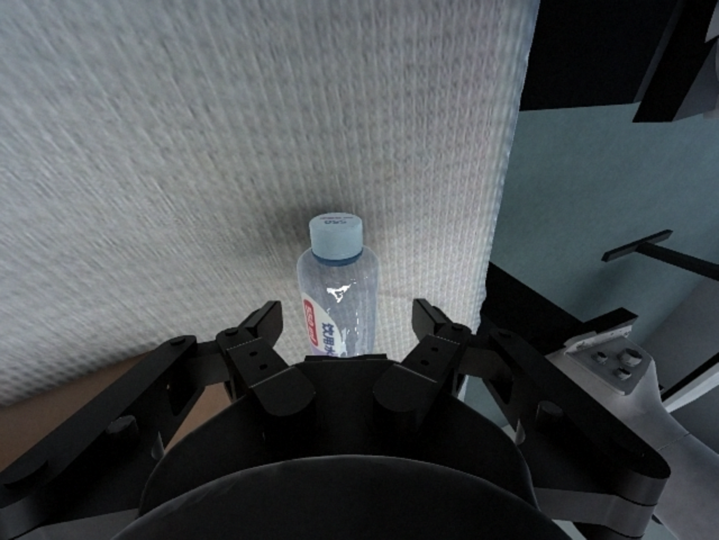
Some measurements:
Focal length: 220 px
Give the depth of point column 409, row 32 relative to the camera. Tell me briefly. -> Around 119 mm.
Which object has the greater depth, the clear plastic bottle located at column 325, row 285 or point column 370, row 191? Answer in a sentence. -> Point column 370, row 191 lies farther out.
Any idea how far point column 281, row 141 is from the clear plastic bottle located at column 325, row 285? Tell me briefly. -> About 89 mm apart.
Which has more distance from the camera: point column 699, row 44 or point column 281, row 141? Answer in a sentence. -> The farther one is point column 699, row 44.
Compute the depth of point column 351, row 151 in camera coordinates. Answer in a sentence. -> The depth is 142 mm.
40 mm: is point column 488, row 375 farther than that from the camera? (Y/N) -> Y
